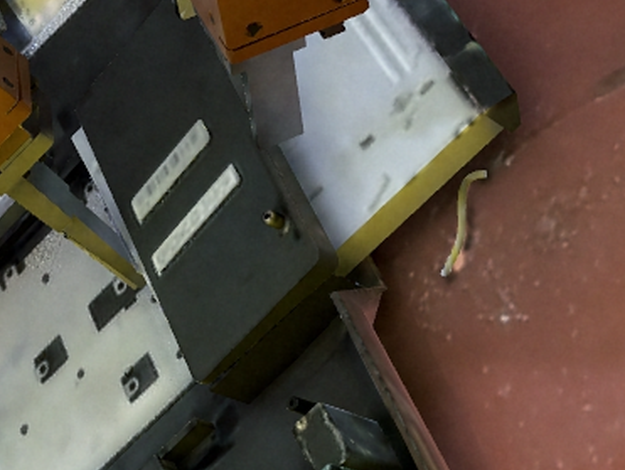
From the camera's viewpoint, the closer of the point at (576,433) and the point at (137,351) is the point at (576,433).
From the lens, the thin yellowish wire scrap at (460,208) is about 62.9cm away.
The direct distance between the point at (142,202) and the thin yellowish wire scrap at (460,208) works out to 12.1cm.
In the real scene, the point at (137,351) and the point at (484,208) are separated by 14.8cm, point to point.
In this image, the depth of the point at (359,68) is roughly 65.0cm.
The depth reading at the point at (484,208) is 62.6cm.
